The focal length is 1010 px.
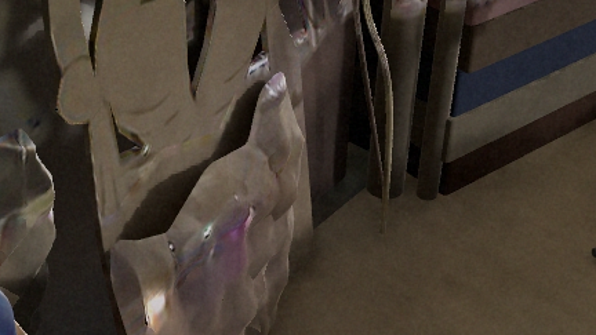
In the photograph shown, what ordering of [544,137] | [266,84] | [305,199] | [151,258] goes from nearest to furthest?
1. [151,258]
2. [266,84]
3. [305,199]
4. [544,137]

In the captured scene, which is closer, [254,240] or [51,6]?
[51,6]

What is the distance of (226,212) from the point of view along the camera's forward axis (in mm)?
476

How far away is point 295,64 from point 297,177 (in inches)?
2.50

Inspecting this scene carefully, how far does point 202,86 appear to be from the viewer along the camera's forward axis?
0.497m

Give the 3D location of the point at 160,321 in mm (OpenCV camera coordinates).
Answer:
(-59, 67, 437)

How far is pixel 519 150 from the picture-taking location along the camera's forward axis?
727mm

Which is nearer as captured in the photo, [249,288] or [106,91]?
[106,91]

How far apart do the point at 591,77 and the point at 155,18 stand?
393 mm

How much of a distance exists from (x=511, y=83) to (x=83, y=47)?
34.3 cm

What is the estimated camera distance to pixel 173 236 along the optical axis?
456mm

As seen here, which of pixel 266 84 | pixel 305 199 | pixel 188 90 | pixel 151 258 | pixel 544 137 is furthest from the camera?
pixel 544 137

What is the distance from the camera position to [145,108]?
466 millimetres

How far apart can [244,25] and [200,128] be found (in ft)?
0.190

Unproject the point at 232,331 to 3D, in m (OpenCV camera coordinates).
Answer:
(-0.033, 0.082, 0.509)

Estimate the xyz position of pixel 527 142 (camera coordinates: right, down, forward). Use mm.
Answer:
(165, -18, 728)

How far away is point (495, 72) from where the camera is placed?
25.83 inches

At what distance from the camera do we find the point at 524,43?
656 mm

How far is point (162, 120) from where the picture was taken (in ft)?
1.571

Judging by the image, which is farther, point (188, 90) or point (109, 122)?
point (188, 90)

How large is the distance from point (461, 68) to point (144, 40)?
25.0 centimetres

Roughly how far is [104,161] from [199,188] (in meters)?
0.046

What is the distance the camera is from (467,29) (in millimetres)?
618
